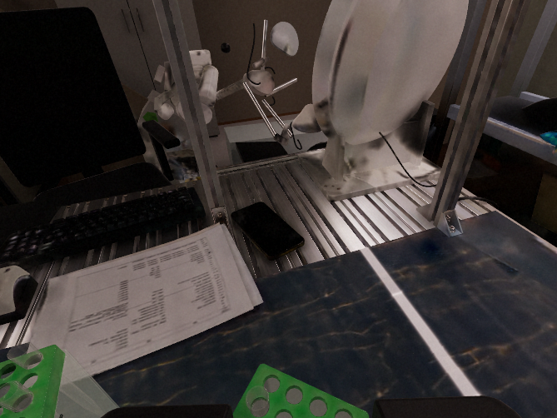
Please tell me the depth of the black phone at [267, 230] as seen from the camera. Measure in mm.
542 mm

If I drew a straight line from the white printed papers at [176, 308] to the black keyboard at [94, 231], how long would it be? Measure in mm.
252 mm

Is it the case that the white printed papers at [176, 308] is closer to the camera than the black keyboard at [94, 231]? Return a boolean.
true

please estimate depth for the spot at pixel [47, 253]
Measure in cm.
52.4 cm

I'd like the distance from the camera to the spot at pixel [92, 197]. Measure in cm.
119.3 cm

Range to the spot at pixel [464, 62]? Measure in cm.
128.3 cm

